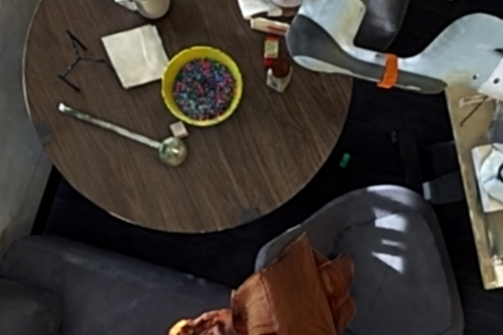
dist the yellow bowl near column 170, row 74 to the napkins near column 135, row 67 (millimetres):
100
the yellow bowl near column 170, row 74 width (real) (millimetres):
176
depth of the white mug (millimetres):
1152
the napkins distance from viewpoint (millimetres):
1183
